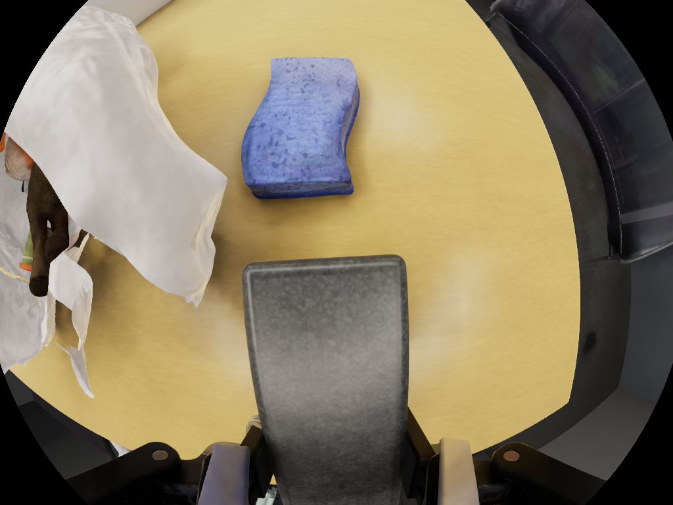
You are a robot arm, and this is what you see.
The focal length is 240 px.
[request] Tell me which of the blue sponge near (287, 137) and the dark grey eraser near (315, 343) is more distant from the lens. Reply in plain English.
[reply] The blue sponge lies farther out.
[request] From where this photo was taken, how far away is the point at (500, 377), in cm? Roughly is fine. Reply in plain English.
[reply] I'd say 15 cm.
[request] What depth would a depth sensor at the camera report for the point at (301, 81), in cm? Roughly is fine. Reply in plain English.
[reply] 14 cm, roughly.
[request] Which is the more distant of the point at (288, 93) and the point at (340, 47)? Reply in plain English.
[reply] That would be the point at (340, 47).
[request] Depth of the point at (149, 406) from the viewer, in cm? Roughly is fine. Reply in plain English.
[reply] The camera is 15 cm from the point at (149, 406).
